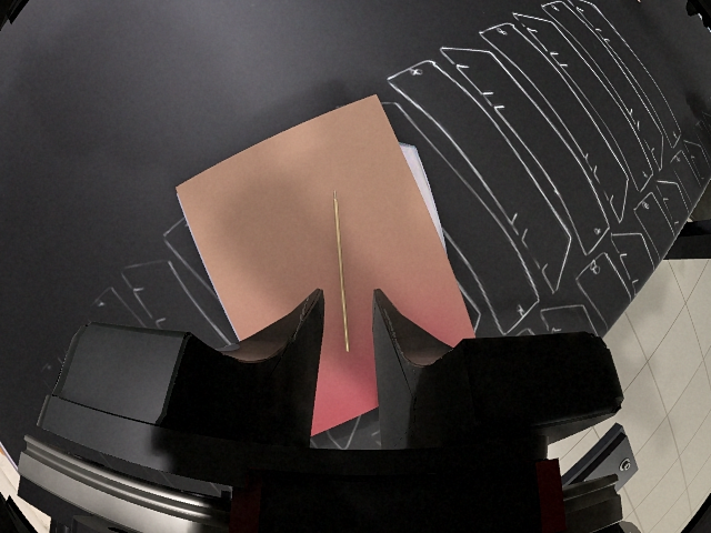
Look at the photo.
How far from the camera would you say pixel <58, 381> is?
[A] 1.4 cm
[B] 2.9 cm
[B] 2.9 cm
Kindly provide the distance between pixel <116, 278> and pixel <298, 312>.
[A] 23.8 cm
[B] 36.5 cm
[A] 23.8 cm
how far is pixel <83, 61> from pixel <64, 146> in real life
[A] 10.6 cm
[B] 6.0 cm
[A] 10.6 cm
Next: pixel <298, 312> or pixel <598, 446>, which is closer to the camera?
[A] pixel <598, 446>
[B] pixel <298, 312>
[B] pixel <298, 312>
Pixel <83, 61> — depth?
[A] 24.4 cm
[B] 34.7 cm
[C] 17.1 cm
[A] 24.4 cm
What is the direct line distance between pixel <598, 446> and pixel <149, 281>?
[A] 205.5 cm
[B] 97.6 cm
[C] 22.0 cm
[D] 46.4 cm
[D] 46.4 cm
